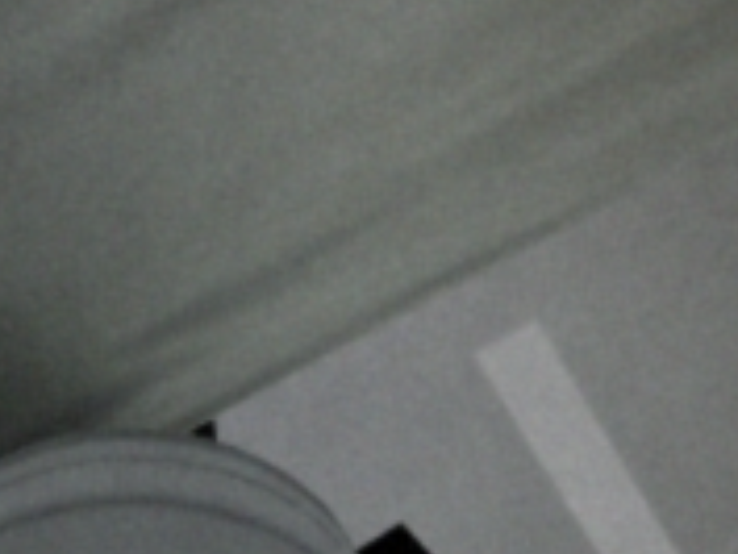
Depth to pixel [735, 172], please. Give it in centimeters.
~112.9cm

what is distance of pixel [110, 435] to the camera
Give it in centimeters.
~9.3cm

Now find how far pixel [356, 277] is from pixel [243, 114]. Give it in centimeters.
~4.2cm

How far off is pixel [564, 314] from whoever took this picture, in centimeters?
~116.4cm

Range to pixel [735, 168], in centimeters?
~112.8cm

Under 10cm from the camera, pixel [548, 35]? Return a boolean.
False

